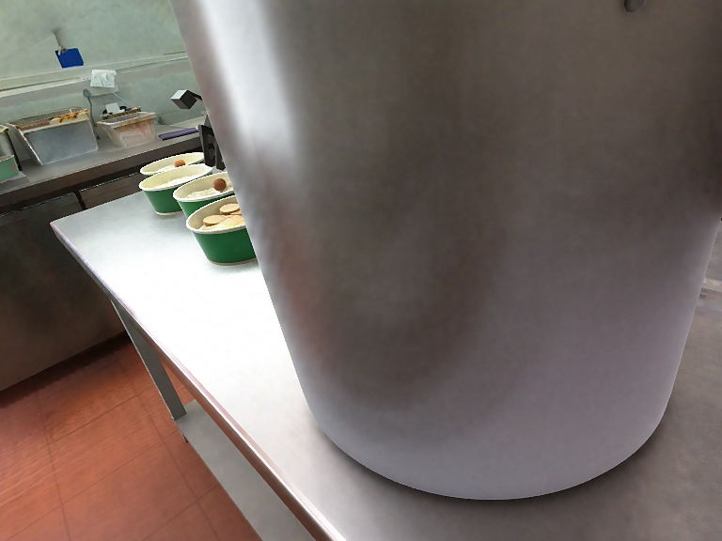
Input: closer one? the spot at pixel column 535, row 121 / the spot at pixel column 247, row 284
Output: The spot at pixel column 535, row 121.
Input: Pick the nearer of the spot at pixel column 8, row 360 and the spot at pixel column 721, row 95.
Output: The spot at pixel column 721, row 95.
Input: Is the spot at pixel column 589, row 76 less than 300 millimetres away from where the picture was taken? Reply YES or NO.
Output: YES.
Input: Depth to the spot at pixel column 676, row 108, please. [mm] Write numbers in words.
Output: One hundred seventy-nine millimetres.
